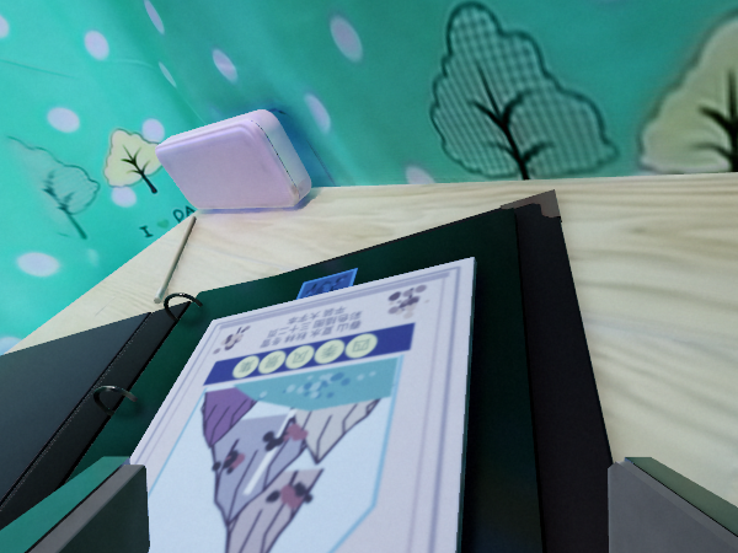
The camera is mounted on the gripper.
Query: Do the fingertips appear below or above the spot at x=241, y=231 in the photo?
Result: In the photo, the fingertips are below the spot at x=241, y=231.
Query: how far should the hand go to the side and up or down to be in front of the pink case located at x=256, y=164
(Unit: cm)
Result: Correction is 8.0 centimetres left and 12.0 centimetres up.
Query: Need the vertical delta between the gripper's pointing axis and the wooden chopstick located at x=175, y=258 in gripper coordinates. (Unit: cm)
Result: 4.0 centimetres up in the wrist view.
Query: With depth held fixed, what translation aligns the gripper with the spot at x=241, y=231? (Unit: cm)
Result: Correction is 10.0 centimetres left and 6.5 centimetres up.
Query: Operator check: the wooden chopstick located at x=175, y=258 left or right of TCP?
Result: That's left.
